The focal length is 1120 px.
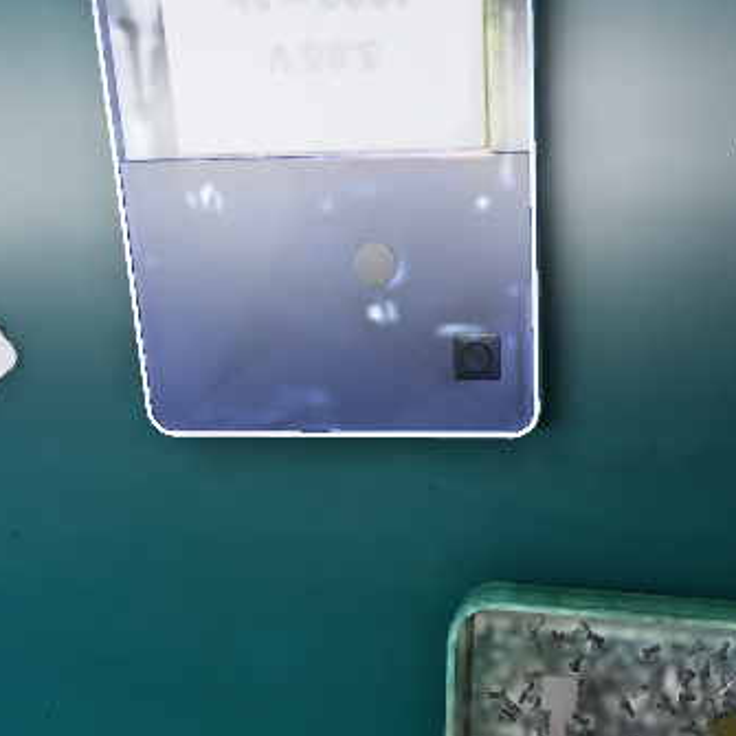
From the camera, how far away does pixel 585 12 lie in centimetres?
20.4

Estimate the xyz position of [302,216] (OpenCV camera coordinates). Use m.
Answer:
(-0.011, -0.027, 0.215)

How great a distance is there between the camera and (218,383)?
0.740 ft

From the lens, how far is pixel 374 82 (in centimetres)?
20.7

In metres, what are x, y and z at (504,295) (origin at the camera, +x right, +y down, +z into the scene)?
(0.026, -0.013, 0.209)

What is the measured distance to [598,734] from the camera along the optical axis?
22.6 cm

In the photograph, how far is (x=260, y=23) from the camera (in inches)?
8.27

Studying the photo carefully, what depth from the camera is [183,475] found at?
0.790 ft

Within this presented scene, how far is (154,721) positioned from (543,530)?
0.334 ft

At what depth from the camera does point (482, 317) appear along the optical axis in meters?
0.211

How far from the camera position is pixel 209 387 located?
226mm

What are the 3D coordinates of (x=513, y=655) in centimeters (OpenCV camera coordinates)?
(3.0, 6.0, 22.7)

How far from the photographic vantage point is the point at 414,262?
0.695 ft
